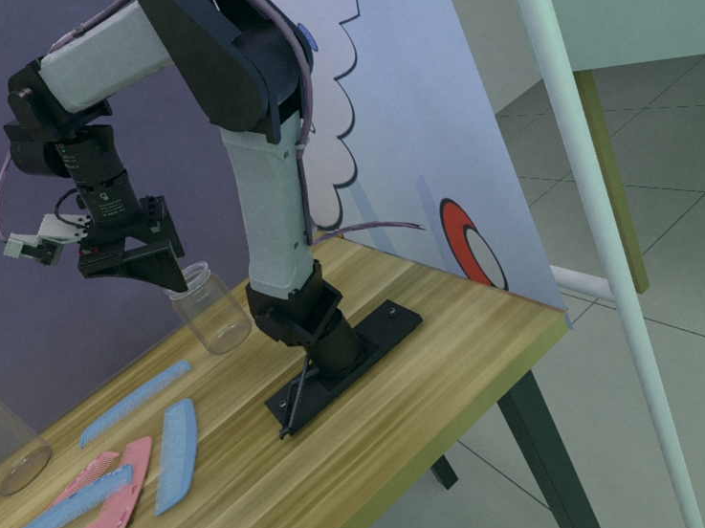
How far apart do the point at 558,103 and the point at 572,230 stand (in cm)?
159.5

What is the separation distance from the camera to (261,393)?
69.4cm

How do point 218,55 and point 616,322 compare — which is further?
point 616,322

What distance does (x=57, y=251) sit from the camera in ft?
2.06

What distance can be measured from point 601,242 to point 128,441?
0.67 meters

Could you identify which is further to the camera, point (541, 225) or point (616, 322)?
point (541, 225)

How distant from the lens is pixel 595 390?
1.35 m

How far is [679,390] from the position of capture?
4.090ft

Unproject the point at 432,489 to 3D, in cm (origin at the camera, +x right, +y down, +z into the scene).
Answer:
(20.4, 57.1, 134.1)

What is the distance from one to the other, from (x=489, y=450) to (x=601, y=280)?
0.87 metres

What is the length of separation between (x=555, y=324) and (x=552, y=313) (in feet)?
0.05

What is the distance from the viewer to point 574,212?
2.04 meters

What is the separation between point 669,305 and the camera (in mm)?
1465

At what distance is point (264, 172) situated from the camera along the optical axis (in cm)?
47.0

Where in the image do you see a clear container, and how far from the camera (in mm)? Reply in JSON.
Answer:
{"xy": [224, 322], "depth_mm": 804}

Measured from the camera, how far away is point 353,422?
0.57m

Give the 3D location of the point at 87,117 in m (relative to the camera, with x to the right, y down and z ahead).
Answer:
(-0.284, -0.157, 0.565)

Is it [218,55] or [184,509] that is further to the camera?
[184,509]

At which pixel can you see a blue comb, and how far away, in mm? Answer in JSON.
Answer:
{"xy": [184, 456], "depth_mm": 656}
